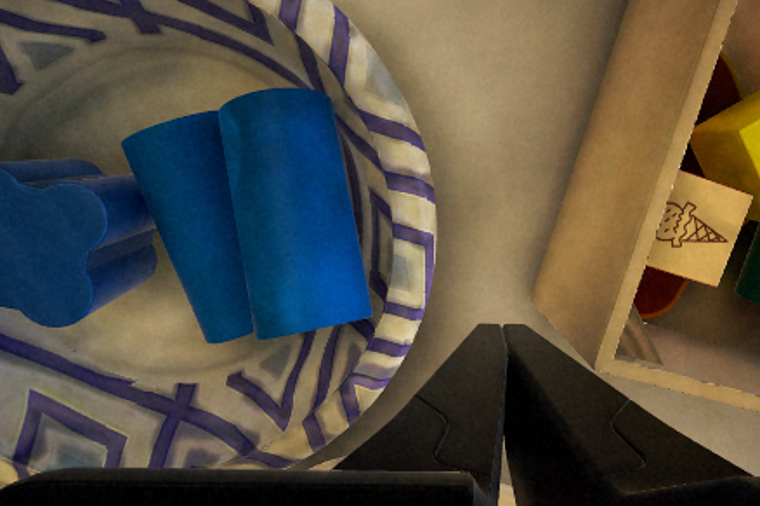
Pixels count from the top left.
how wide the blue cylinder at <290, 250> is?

About 2.8 cm.

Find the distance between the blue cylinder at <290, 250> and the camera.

13.9 cm, roughly.

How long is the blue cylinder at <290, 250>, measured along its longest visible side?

I'd say 5.9 cm.

